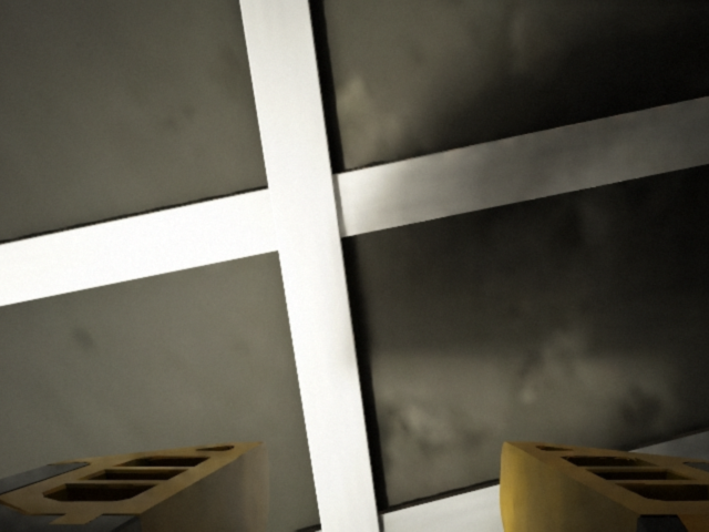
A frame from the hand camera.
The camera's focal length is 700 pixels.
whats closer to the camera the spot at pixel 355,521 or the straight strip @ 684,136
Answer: The straight strip @ 684,136.
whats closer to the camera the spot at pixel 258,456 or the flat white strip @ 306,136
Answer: The spot at pixel 258,456.
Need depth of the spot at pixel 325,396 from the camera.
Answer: ~16.4 centimeters.
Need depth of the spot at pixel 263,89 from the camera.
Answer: ~14.9 centimeters.
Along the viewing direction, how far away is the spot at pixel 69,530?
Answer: ~6.3 centimeters.
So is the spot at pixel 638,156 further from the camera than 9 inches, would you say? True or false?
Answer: False.
